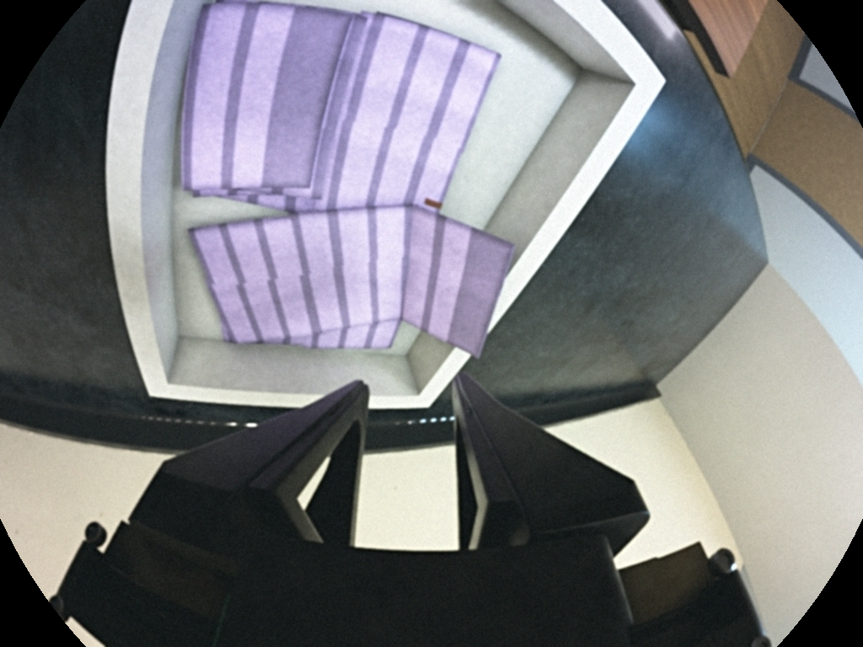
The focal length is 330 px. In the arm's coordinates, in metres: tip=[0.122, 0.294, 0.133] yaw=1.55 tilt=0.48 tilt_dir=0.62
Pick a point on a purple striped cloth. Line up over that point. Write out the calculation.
Purple striped cloth: at (367, 113)
Going straight down, the gripper lands at: (358, 201)
Gap right in the image ~ 0.012 m
Gap up in the image ~ 0.059 m
Image right, in the arm's axes = (cos(yaw), sin(yaw)) = (cos(1.55), sin(1.55)) = (0.021, 1.000)
Image up, in the arm's axes = (-sin(yaw), cos(yaw)) = (-1.000, 0.021)
Move = gap right * image right + gap up * image up = 0.012 * (0.021, 1.000) + 0.059 * (-1.000, 0.021) = (-0.059, 0.013) m
New position = tip + move = (0.122, 0.294) + (-0.059, 0.013) = (0.063, 0.307) m
Distance to move = sqrt((-0.059)**2 + 0.013**2) = 0.060 m
Lined up before the move (within 0.02 m)? 0.060 >= 0.02, so no
